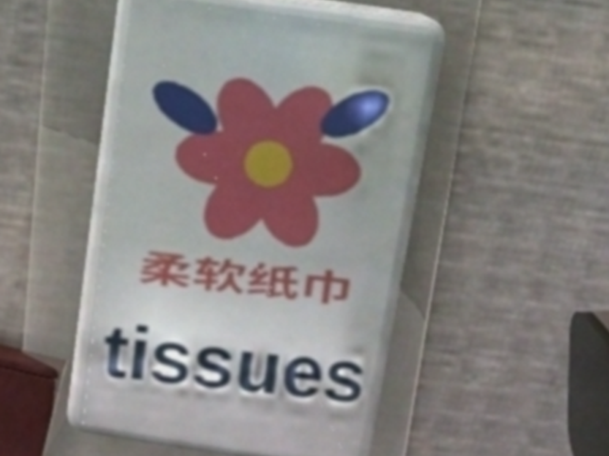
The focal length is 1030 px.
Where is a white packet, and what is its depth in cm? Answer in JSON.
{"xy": [212, 228], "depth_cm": 22.4}
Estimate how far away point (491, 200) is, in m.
0.245
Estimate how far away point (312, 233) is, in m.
0.225
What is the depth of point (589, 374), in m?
0.135
